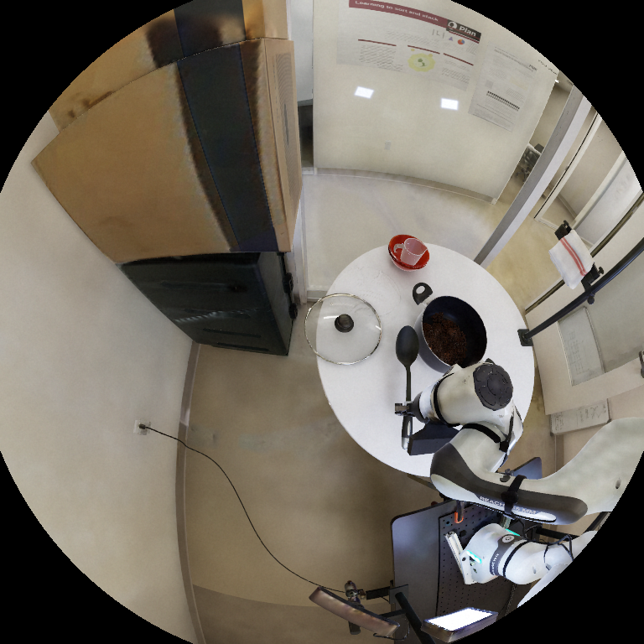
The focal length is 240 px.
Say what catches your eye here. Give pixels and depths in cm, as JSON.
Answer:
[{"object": "black box", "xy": [256, 294], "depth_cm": 79.7}, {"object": "cloth", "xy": [569, 258], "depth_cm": 47.3}, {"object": "black spoon", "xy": [408, 355], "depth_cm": 64.9}, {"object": "carton", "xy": [157, 156], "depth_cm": 32.7}, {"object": "glass pot lid", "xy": [329, 327], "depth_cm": 72.7}, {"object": "black pot", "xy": [466, 313], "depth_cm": 71.5}]

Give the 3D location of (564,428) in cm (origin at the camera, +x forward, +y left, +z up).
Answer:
(103.8, -191.1, -83.5)

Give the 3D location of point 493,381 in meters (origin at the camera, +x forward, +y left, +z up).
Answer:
(0.260, -0.234, -0.082)

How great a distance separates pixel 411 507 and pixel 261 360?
132.4 centimetres

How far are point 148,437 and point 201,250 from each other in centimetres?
94.9

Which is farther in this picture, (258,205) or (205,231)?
(205,231)

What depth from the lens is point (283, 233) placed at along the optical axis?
571 mm

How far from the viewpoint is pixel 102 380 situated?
0.621 metres

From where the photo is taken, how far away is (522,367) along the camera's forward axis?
2.283ft

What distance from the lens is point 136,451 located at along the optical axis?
0.746 meters

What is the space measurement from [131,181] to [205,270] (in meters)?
0.369

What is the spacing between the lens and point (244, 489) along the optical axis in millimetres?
1103

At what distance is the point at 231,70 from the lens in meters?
0.202

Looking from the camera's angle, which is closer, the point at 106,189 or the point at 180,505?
the point at 106,189

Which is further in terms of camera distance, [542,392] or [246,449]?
[542,392]

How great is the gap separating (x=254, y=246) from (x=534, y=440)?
2.224 m

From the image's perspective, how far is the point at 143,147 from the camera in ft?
0.974

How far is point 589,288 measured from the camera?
0.404 m
